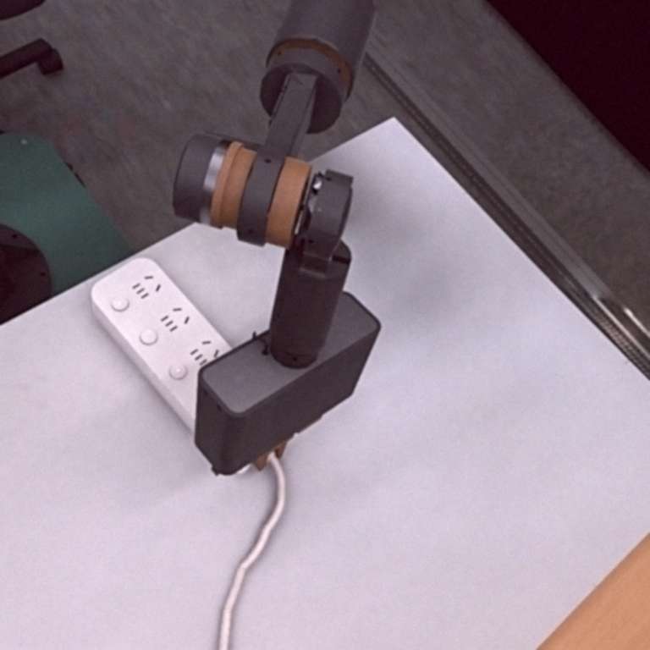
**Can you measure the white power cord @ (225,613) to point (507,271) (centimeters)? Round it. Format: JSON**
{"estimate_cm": 45}

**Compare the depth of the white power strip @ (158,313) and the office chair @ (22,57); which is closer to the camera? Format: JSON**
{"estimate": "white power strip"}

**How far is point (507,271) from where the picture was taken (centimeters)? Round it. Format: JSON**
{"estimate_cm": 82}

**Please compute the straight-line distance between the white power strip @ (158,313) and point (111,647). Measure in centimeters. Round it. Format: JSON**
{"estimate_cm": 28}

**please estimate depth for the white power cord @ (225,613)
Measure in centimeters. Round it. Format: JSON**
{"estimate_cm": 61}

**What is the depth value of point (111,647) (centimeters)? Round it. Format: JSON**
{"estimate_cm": 59}

